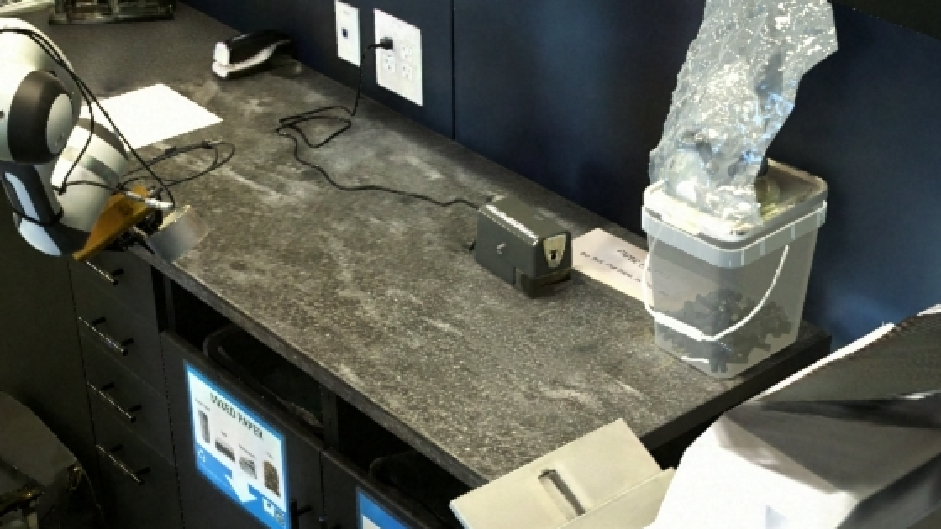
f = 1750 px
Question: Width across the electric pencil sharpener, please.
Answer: 0.12 m

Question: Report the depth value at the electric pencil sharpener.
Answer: 2.69 m

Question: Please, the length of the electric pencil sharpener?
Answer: 0.18 m

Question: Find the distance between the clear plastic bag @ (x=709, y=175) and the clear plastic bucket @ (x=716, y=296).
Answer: 0.17 m

